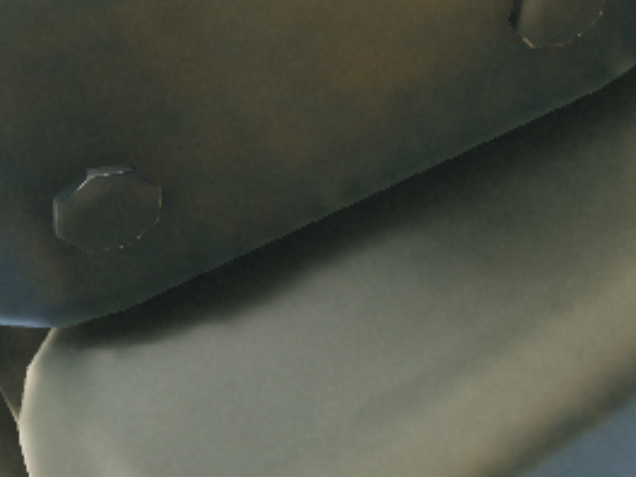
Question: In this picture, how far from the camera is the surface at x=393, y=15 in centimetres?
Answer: 10.2 cm

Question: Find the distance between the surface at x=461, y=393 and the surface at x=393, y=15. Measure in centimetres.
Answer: 2.9 cm

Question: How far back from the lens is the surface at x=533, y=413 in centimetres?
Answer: 11.3 cm

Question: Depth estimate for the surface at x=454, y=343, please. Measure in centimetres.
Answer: 11.4 cm

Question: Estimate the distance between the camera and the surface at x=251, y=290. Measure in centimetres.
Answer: 12.0 cm

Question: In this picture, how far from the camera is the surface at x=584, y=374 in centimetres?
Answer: 11.4 cm

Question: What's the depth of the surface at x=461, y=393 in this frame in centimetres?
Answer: 11.3 cm

